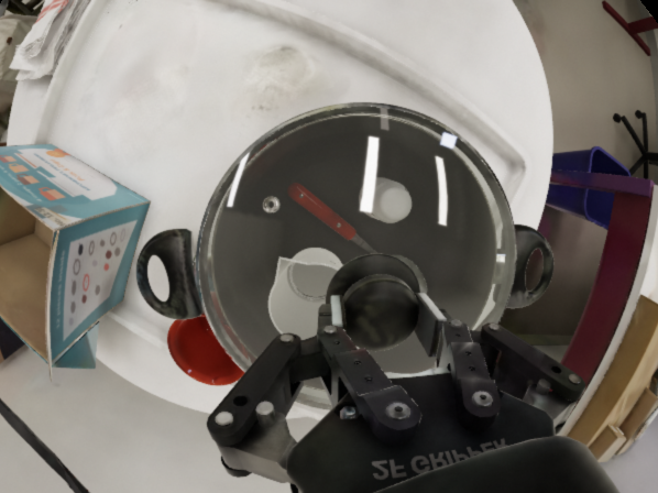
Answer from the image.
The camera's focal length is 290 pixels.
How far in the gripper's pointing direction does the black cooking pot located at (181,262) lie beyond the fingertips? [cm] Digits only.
5.3

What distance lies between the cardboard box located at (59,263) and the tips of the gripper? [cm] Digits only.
25.7

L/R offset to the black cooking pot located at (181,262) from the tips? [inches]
left 5.8

